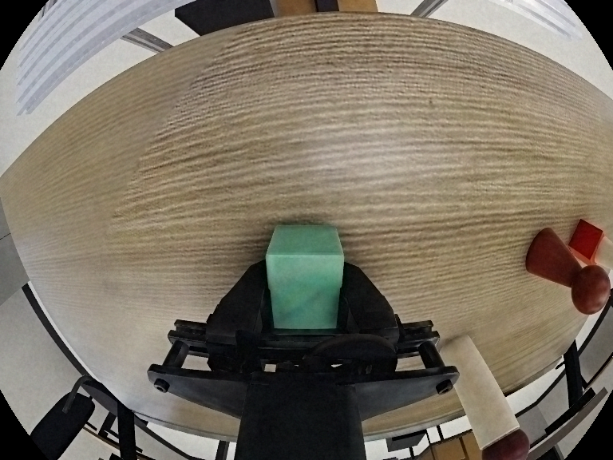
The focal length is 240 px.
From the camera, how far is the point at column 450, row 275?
12.5 cm
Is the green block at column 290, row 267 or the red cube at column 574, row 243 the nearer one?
the green block
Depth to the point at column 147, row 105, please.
9.0 cm
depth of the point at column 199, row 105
9.2 cm
